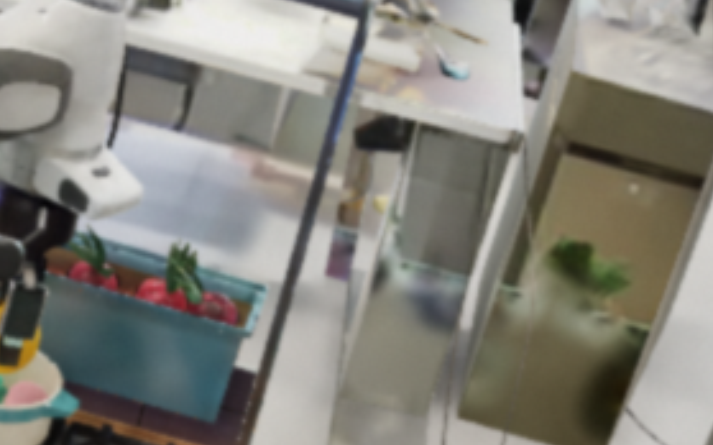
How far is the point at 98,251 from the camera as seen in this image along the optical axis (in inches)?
79.86

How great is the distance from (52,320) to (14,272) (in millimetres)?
619

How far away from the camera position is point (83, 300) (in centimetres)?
202.3

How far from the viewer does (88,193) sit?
1787 mm

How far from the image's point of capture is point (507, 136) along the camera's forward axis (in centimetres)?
312.6

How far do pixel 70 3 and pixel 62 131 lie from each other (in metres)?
0.112

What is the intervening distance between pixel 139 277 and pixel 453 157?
1.225 meters

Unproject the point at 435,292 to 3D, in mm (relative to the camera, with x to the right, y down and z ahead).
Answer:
(123, 109, 3346)

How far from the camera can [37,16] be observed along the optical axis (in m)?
1.741

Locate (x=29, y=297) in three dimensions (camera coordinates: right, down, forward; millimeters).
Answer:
(-279, 64, 1828)

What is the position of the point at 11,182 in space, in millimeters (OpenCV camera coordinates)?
(-292, -34, 1815)

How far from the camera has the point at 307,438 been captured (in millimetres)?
3348

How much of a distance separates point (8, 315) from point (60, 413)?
5.56 inches

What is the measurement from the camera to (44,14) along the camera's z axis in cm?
174.3

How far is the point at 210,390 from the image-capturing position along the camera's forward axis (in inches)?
80.89

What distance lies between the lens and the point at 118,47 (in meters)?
1.783
